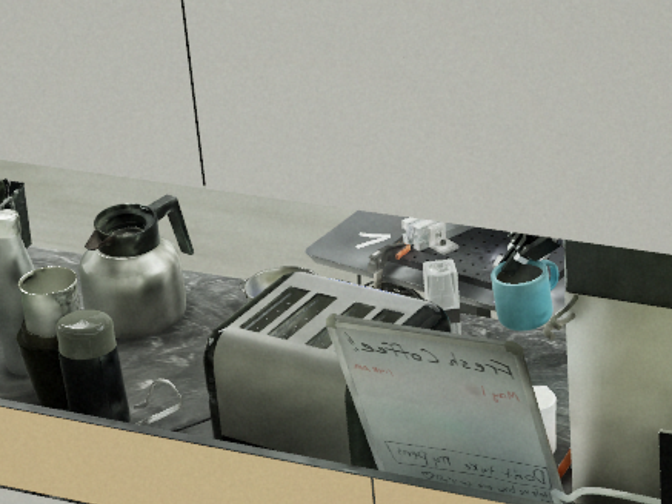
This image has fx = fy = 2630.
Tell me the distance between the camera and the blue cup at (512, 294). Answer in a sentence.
The blue cup at (512, 294) is at a depth of 390 cm.
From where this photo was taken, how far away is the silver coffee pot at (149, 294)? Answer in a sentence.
Looking through the camera, the silver coffee pot at (149, 294) is about 406 cm away.
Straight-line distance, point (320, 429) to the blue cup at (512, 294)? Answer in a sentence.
The distance separating point (320, 429) and the blue cup at (512, 294) is roughly 42 cm.
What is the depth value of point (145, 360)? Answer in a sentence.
By my estimate, point (145, 360) is 403 cm from the camera.
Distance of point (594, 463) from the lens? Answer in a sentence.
Point (594, 463) has a depth from the camera of 350 cm.
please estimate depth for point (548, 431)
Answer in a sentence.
Along the camera's viewing axis, point (548, 431) is 367 cm out.
